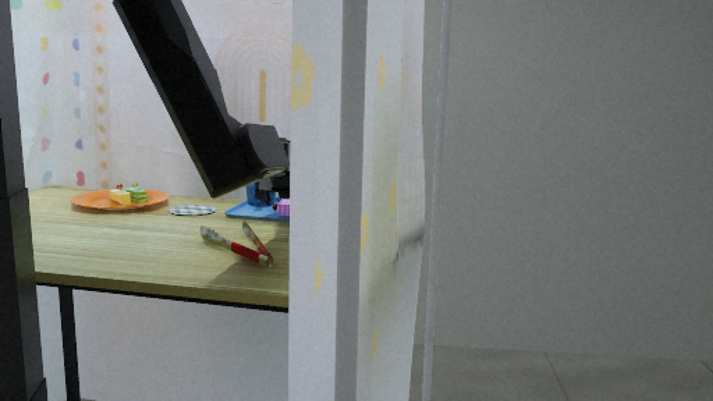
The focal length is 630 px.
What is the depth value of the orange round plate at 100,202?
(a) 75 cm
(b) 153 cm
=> (b)
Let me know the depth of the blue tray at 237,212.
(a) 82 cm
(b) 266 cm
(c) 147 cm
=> (c)
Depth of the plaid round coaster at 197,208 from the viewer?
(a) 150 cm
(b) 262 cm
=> (a)
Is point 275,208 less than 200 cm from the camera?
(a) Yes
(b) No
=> (a)
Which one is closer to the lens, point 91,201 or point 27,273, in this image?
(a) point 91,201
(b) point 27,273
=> (b)
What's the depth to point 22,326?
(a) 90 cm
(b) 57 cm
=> (a)
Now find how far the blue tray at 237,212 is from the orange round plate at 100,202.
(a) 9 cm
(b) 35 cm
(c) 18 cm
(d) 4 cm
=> (b)
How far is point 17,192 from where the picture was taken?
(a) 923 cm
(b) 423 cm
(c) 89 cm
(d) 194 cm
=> (c)
